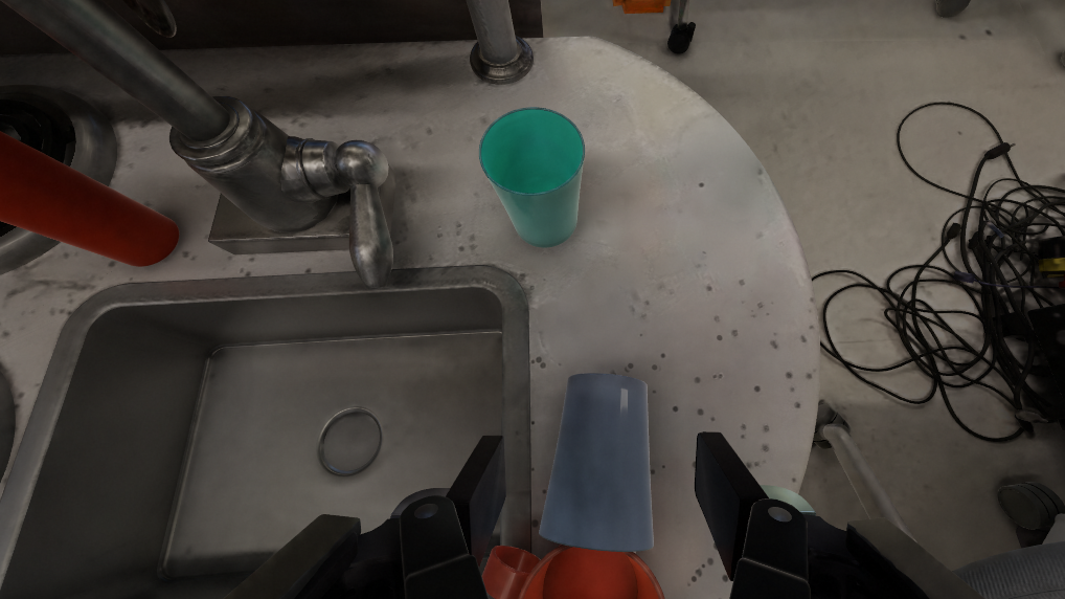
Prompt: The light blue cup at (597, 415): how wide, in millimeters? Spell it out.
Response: forty-one millimetres

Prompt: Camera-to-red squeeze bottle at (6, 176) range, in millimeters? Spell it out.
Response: one hundred sixty-seven millimetres

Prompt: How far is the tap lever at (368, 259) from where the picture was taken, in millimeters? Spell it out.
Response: two hundred two millimetres

